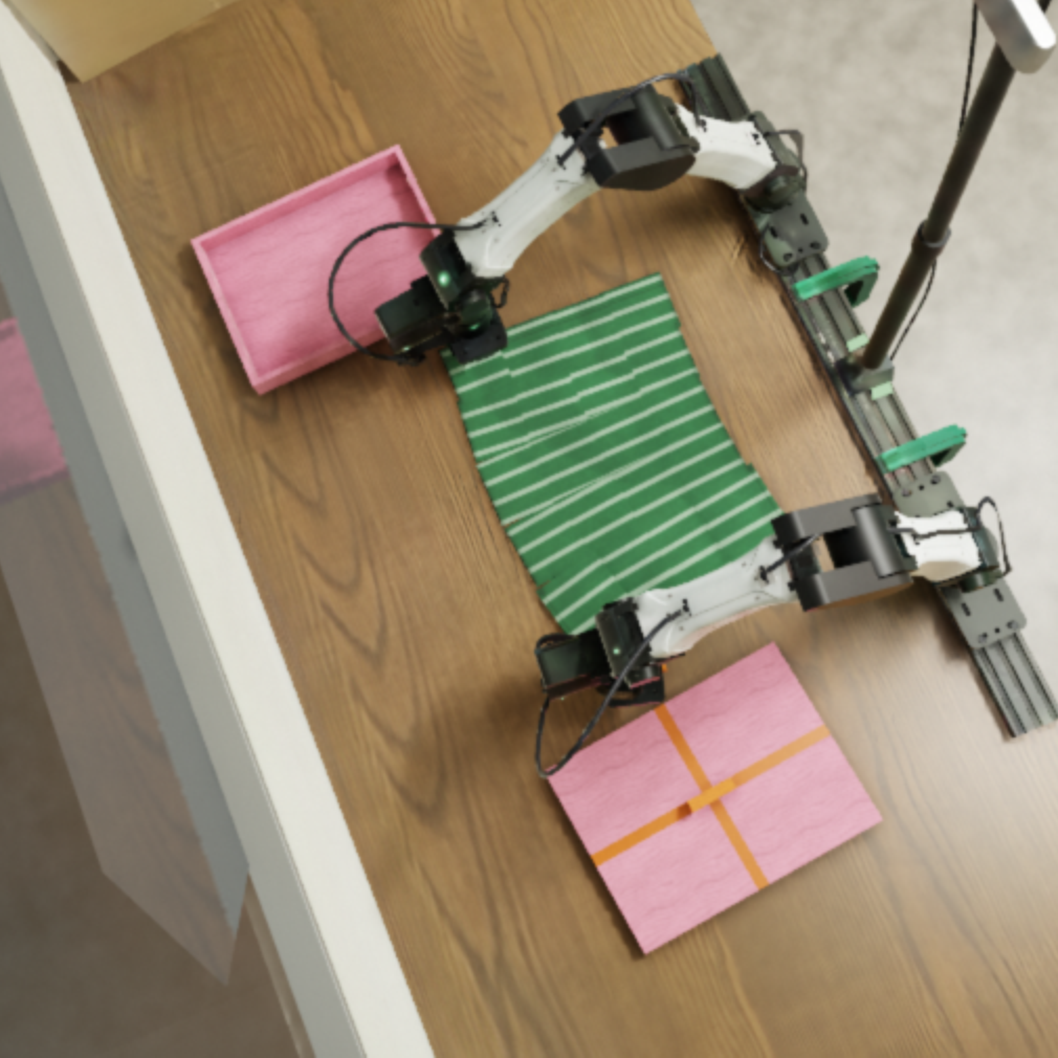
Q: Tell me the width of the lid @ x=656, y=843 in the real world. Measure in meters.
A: around 0.30 metres
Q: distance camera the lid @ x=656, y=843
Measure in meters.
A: around 1.76 metres
